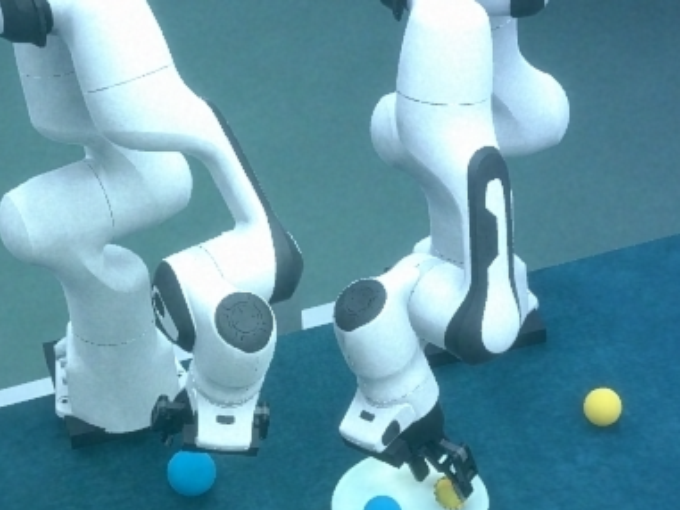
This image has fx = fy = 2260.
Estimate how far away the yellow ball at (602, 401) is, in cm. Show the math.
Actual size ≈ 4.9 cm
Opposite edges: (602, 388), (602, 426)
Size in pixels = 426 - 388 = 38 px
Depth = focal length × actual size / size in pixels = 2260 × 4.9 / 38 = 291.4 cm
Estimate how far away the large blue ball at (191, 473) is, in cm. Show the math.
Actual size ≈ 6.1 cm
Opposite edges: (168, 473), (215, 473)
Size in pixels = 215 - 168 = 47 px
Depth = focal length × actual size / size in pixels = 2260 × 6.1 / 47 = 293.3 cm
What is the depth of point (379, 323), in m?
2.626
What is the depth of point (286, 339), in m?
3.171
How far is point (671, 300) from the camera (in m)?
3.168
